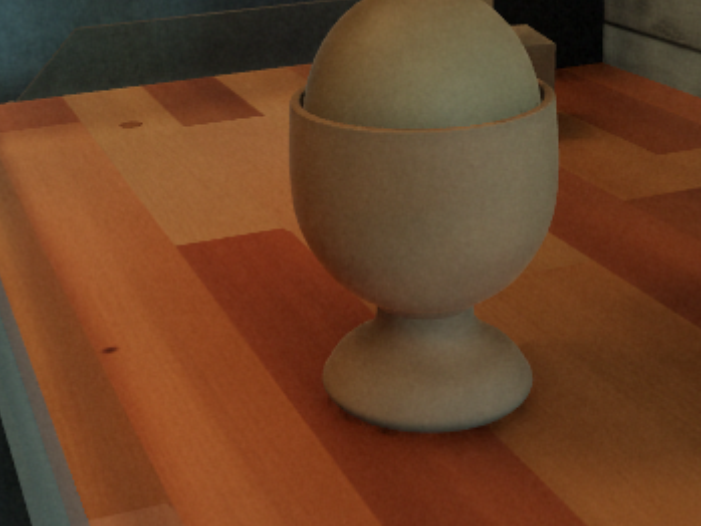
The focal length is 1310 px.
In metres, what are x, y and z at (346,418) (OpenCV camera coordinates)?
(-0.001, 0.029, 0.252)

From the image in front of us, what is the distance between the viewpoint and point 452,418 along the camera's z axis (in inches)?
9.57

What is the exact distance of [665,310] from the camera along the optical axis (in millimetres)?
293

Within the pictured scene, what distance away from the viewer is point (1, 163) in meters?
0.41

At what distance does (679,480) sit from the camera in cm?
23.0

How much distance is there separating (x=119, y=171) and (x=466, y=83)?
0.648ft

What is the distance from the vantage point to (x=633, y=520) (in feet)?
0.72

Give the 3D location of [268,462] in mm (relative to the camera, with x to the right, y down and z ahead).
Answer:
(-15, 35, 237)

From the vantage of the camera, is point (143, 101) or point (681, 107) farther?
point (143, 101)

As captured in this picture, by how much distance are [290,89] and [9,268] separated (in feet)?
0.59

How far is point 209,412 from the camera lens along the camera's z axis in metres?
0.26

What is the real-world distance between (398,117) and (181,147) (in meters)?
0.21

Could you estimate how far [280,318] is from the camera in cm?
29.4

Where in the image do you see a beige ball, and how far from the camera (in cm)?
(356, 77), 22.3 cm

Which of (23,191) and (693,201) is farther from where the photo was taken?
(23,191)

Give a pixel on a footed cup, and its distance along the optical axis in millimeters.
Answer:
(400,247), 226 millimeters

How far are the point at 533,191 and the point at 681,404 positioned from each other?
5.5cm

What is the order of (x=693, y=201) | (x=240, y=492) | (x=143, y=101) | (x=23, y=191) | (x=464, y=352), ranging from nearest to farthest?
(x=240, y=492) < (x=464, y=352) < (x=693, y=201) < (x=23, y=191) < (x=143, y=101)

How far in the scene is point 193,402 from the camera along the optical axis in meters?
0.26
